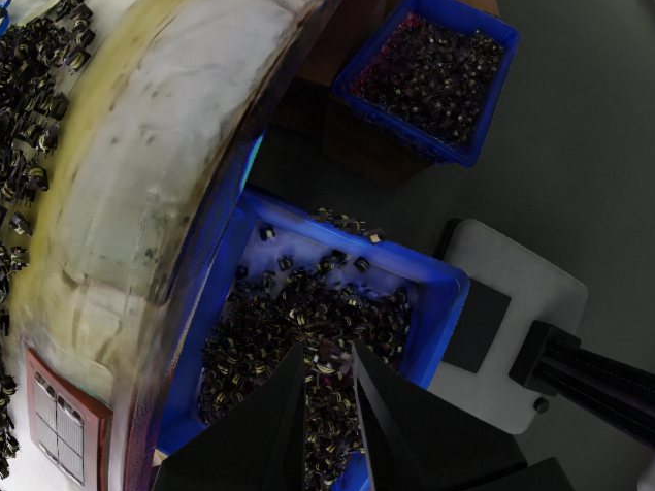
Could you estimate how far the test plate at column 69, row 447 is from the camera?
10.8 centimetres
Roughly how far is the coil at column 75, row 58 from the test plate at column 69, row 447 in the actual scene?
24.8 centimetres
How far does the blue bin at column 475, row 21 lie from the point of view of this shot?
42.5 centimetres
Estimate the extra distance from the camera to the point at column 459, row 372 compared with the point at column 259, row 196.
32.8 centimetres
Tell me: the coil at column 75, row 58 or the point at column 375, row 183, which is nearer the camera?
the coil at column 75, row 58
Please tell me the depth of the point at column 462, row 116 as seen from the camera.
40.2 centimetres
